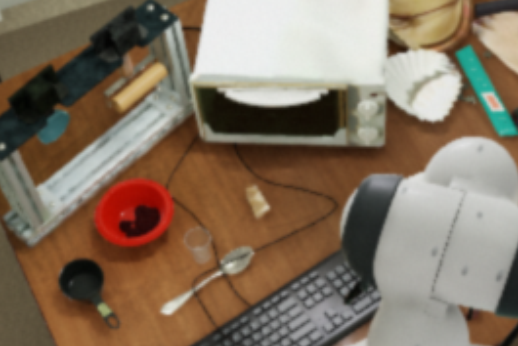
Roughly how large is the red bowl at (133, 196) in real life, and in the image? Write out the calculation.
Real span ~ 14.8 cm
Opposite edges: (96, 225), (171, 199)
Span in the image = sqrt((171 - 96)**2 + (225 - 199)**2) = 79 px
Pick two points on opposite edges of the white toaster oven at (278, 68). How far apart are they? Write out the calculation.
Real span ~ 34.3 cm
Opposite edges: (195, 68), (386, 68)
Span in the image = 386 - 195 = 191 px
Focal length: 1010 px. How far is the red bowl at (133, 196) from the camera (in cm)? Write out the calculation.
Distance from the camera = focal length * real span / span in the image = 1010 * 14.8 / 79 = 189.2 cm
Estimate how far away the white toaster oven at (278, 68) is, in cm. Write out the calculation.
Distance from the camera = focal length * real span / span in the image = 1010 * 34.3 / 191 = 181.4 cm
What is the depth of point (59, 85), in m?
1.78
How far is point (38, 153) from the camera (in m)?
2.06
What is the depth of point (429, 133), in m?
1.95
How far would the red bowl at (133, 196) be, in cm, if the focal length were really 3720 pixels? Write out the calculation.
Distance from the camera = focal length * real span / span in the image = 3720 * 14.8 / 79 = 696.9 cm
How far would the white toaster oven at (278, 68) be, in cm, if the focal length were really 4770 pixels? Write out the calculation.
Distance from the camera = focal length * real span / span in the image = 4770 * 34.3 / 191 = 856.6 cm
